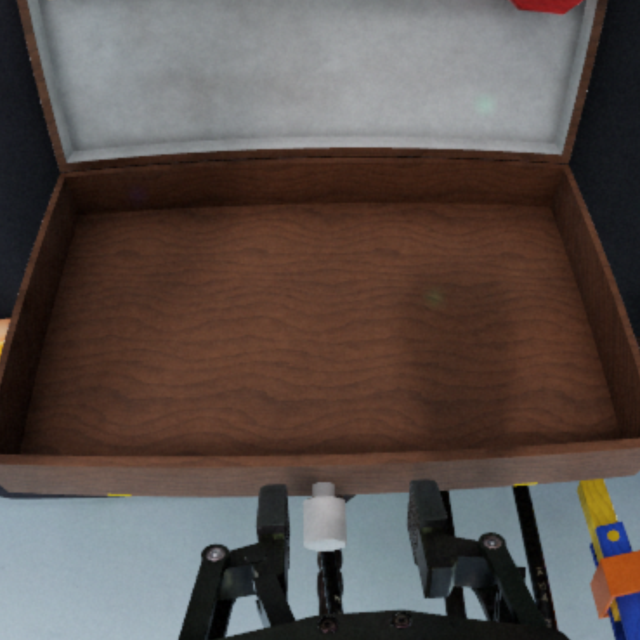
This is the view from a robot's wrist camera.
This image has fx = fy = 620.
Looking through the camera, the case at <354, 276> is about 29 cm away.
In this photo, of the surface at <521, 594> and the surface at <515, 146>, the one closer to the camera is the surface at <521, 594>.
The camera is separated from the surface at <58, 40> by 26 cm.
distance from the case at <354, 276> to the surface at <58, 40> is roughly 18 cm
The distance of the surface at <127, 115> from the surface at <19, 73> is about 6 cm.
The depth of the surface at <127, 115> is 29 cm.
